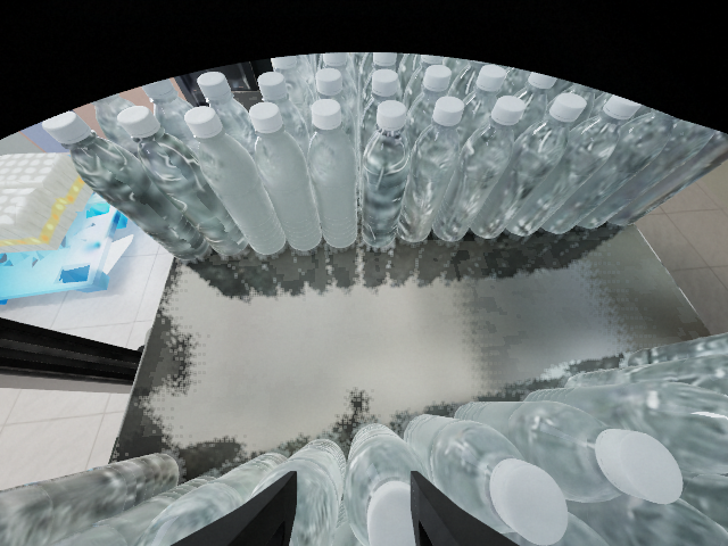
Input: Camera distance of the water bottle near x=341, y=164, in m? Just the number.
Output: 0.278
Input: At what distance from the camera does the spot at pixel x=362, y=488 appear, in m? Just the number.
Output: 0.139
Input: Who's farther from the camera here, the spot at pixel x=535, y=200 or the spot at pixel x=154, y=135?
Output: spot at pixel x=535, y=200
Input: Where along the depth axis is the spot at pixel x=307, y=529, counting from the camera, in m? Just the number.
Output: 0.130
